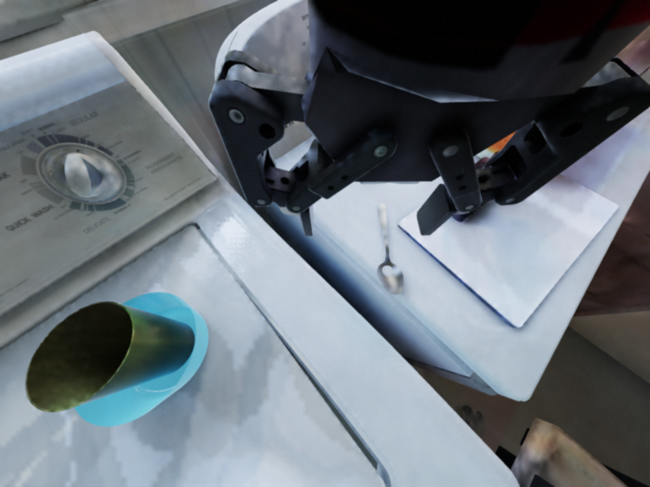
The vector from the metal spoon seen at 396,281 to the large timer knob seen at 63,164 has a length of forty-four centimetres.
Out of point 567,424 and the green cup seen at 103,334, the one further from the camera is point 567,424.
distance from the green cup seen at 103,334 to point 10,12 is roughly forty-seven centimetres
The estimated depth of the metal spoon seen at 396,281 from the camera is twenty-seven centimetres.
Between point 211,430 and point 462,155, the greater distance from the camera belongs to point 211,430.
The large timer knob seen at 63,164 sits twenty-three centimetres from the camera.
